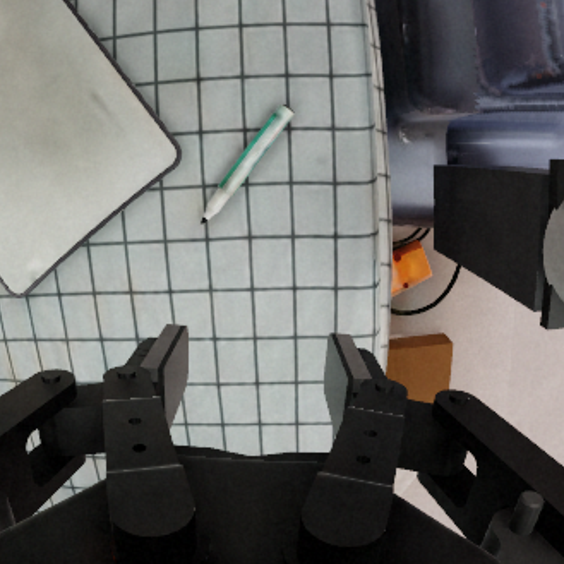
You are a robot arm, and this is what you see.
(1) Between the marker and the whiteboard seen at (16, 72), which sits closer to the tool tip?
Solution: The marker
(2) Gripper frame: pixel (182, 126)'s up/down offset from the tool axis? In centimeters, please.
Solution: Up by 9.5 cm
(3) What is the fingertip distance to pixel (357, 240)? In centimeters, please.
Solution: 28.1 cm
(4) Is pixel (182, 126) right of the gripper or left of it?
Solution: Left
